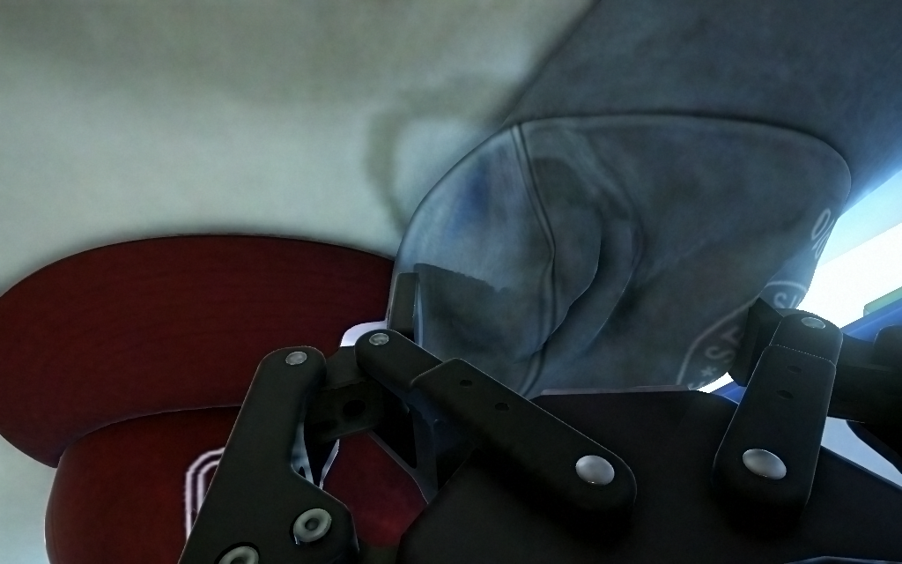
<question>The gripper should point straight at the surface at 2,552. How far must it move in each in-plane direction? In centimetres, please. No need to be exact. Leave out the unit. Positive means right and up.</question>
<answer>-29, -19</answer>
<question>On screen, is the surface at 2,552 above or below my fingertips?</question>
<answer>below</answer>
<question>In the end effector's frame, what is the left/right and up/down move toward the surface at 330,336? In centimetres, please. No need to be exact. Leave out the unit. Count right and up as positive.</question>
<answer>-8, -3</answer>
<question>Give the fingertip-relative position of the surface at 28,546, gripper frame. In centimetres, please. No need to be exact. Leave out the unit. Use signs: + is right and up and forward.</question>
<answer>-28, -19, +3</answer>
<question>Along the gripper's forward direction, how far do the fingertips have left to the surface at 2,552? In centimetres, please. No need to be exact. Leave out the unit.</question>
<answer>3</answer>
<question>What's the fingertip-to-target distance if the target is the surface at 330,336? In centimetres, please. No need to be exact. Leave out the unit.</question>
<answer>8</answer>
